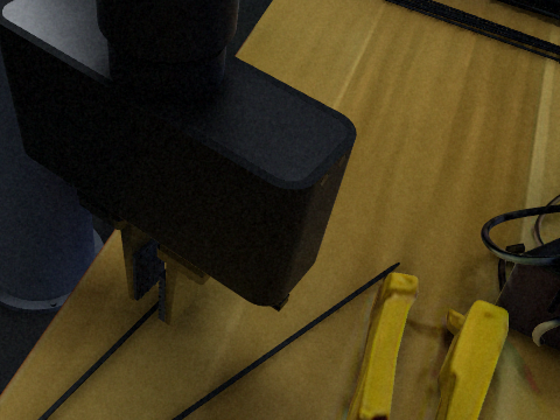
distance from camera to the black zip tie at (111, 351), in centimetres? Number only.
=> 35.7
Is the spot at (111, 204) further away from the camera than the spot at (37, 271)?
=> No.
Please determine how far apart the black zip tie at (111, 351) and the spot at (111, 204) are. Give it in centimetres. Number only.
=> 9.3
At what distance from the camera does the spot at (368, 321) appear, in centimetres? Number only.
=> 39.4
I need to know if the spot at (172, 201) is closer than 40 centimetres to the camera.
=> Yes.
